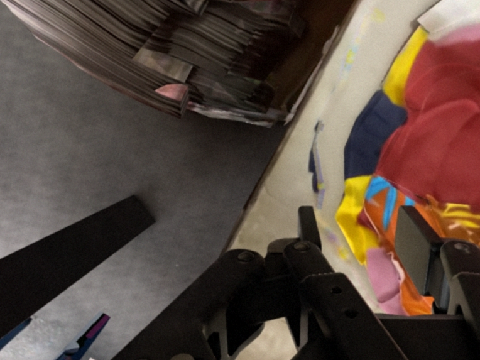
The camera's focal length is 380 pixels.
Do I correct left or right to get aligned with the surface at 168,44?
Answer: left
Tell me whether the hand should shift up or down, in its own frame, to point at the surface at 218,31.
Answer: up
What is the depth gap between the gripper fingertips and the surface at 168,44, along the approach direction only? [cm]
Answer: around 34.2 cm
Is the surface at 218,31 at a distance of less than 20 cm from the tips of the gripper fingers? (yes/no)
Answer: no
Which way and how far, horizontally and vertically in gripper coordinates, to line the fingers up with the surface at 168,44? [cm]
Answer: 17.2 cm to the left, 8.0 cm up
